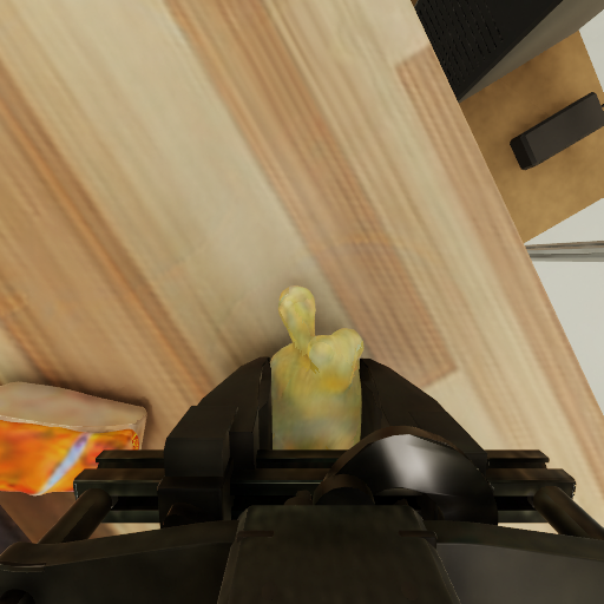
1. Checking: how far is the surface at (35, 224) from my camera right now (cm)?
11.4 cm
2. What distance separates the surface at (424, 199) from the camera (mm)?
116 mm
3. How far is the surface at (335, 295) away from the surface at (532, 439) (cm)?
10.8 cm
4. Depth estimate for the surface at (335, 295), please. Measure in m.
0.120 m
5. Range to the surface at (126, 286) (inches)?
4.6 in
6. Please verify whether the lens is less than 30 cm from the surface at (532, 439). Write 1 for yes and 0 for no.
1
